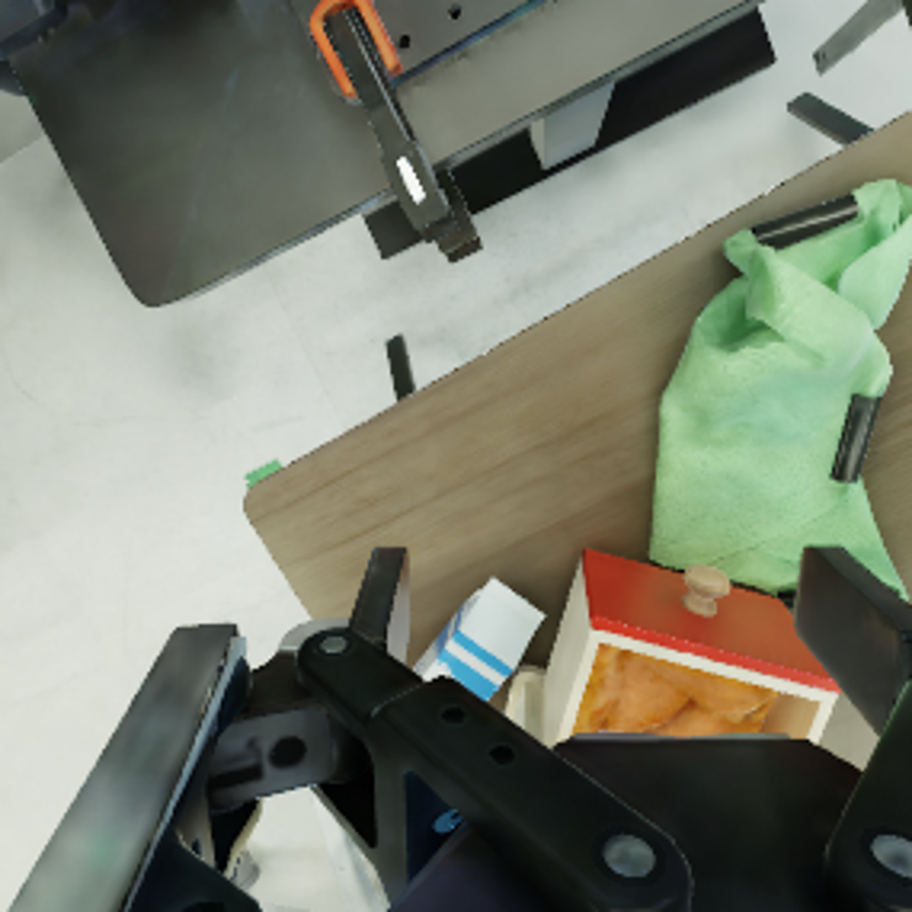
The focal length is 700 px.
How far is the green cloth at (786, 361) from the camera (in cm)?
37.8
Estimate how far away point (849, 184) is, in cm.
35.5
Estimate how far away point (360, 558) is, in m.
0.432
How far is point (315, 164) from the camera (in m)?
0.335
